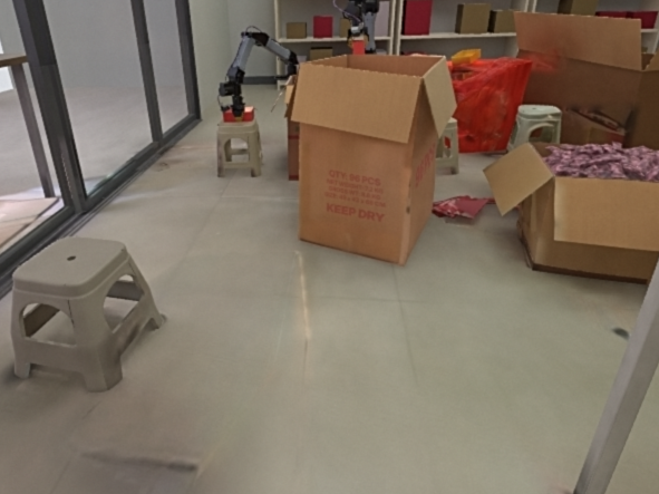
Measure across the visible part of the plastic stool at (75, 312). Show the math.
Physical size ≈ 40.1 cm
Endpoints: (11, 310), (161, 317)
Size in the image = √((161 − 11)² + (317 − 310)²) = 150 px
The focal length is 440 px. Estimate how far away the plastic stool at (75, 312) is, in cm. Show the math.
Depth = focal length × physical size / size in the image = 440 × 40.1 / 150 = 117.6 cm
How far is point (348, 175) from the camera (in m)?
1.591
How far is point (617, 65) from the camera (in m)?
2.217
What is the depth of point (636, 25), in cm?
202.4
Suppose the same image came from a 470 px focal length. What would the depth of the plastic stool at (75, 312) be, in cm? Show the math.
Depth = focal length × physical size / size in the image = 470 × 40.1 / 150 = 125.6 cm
